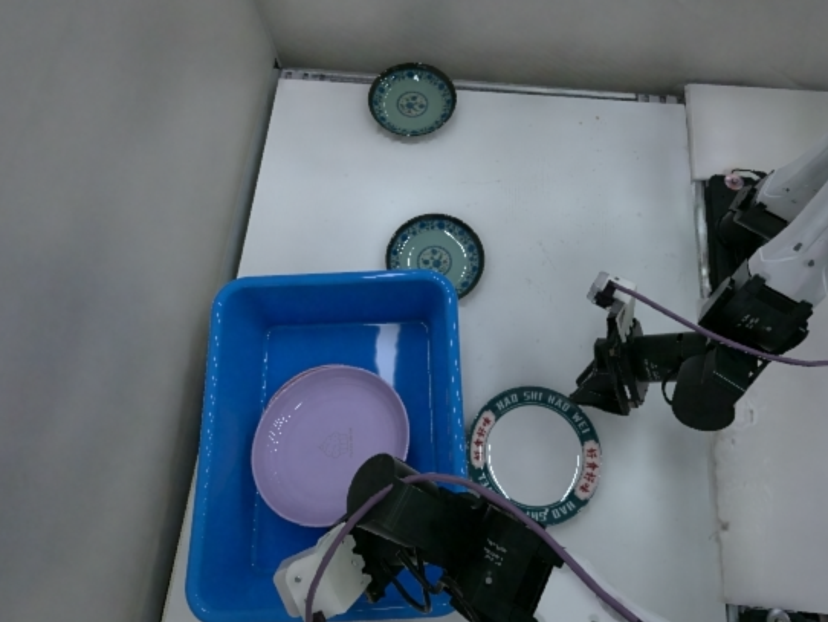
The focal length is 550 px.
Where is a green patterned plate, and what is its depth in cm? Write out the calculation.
Pixel: (417, 97)
Edge pixels: (368, 99), (456, 99)
Apparent size = 456 - 368 = 88 px
Actual size: about 15.0 cm
Depth = focal length * actual size / apparent size = 550 * 15.0 / 88 = 93.8 cm
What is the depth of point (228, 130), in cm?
83.7
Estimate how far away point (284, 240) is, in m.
0.869
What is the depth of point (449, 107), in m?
0.938
